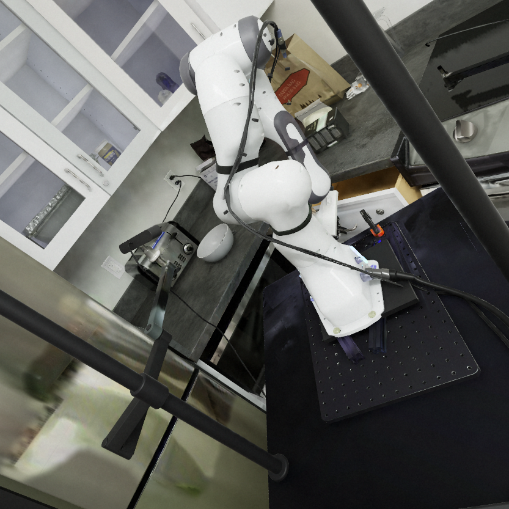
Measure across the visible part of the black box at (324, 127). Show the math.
Physical span: about 11.8 cm
Edge pixels: (318, 118), (335, 144)
Span in the image = sqrt((335 - 318)^2 + (144 - 118)^2) = 31 px
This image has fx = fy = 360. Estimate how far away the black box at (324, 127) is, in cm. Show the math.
Distance from the camera = focal length * physical span / span in the image = 360 * 11.8 / 31 = 137.0 cm
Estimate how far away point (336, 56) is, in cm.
155.2
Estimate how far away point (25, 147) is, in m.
1.22
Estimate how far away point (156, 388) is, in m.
0.62
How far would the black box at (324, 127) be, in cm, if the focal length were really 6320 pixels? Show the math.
Distance from the camera = focal length * physical span / span in the image = 6320 * 11.8 / 31 = 2405.7 cm
